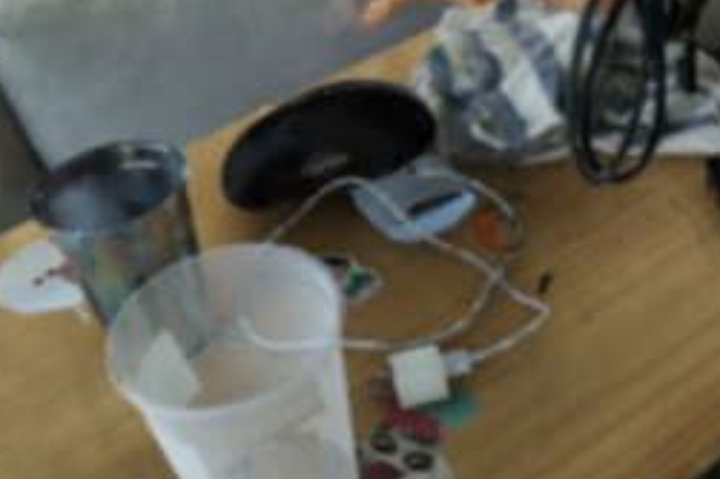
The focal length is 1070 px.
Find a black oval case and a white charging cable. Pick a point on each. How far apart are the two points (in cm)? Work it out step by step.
Black oval case: at (371, 116), depth ≈ 76.0 cm
White charging cable: at (463, 365), depth ≈ 64.2 cm
Offset in the image plane ≈ 16.9 cm
Depth offset = 76.0 − 64.2 = 11.8 cm
Straight-line distance = √(offset in the image plane² + depth offset²) = √(16.9² + 11.8²) = 20.6 cm
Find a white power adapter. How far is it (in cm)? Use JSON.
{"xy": [428, 374], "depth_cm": 63.2}
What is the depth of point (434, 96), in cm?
81.6
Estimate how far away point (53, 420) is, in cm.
66.8
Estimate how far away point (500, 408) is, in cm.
63.7
